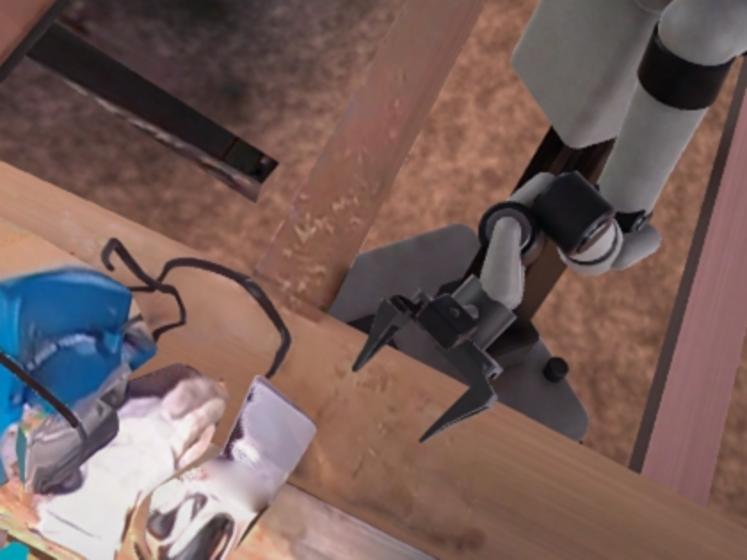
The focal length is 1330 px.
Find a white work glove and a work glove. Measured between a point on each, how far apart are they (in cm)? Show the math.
White work glove: pixel (84, 528), depth ~ 123.5 cm
Work glove: pixel (184, 514), depth ~ 126.2 cm
Difference across the image ~ 9.0 cm
Depth difference = 126.2 - 123.5 = 2.7 cm
Straight-line distance = sqrt(difference across the image**2 + depth difference**2) = sqrt(9.0**2 + 2.7**2) = 9.4 cm
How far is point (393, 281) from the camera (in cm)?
242.4
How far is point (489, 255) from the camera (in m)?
1.229
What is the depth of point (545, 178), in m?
1.253
